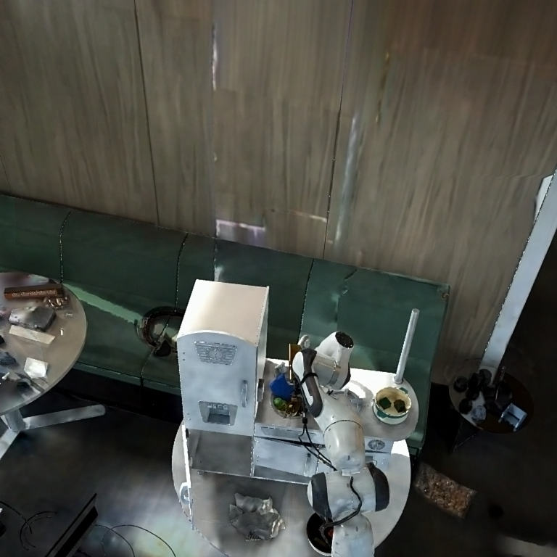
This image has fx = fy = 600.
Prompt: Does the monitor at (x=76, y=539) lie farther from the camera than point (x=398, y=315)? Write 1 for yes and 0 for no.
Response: 0

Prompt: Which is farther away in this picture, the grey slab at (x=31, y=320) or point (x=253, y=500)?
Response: grey slab at (x=31, y=320)

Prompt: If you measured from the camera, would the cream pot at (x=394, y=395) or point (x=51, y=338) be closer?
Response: cream pot at (x=394, y=395)

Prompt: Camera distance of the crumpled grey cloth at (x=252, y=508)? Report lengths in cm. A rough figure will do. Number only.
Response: 229

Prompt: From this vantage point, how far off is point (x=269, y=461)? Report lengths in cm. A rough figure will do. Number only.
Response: 226

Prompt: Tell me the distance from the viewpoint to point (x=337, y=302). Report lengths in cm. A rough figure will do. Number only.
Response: 333

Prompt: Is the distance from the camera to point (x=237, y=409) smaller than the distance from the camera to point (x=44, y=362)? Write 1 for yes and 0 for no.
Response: 1

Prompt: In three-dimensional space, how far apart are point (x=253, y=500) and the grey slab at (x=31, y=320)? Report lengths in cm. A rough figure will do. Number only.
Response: 150

